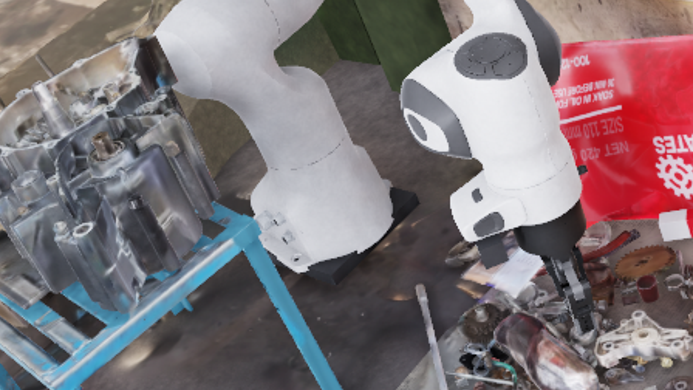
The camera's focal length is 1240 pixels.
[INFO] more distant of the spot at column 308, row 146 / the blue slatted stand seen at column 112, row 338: the spot at column 308, row 146
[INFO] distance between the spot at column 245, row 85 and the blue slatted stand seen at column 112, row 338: 0.39 m
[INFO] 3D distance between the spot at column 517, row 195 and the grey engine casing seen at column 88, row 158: 0.41 m
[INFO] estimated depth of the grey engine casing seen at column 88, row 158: 1.19 m
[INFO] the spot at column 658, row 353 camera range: 1.24 m
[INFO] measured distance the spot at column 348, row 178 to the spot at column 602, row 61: 0.38 m
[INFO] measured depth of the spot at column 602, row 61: 1.35 m
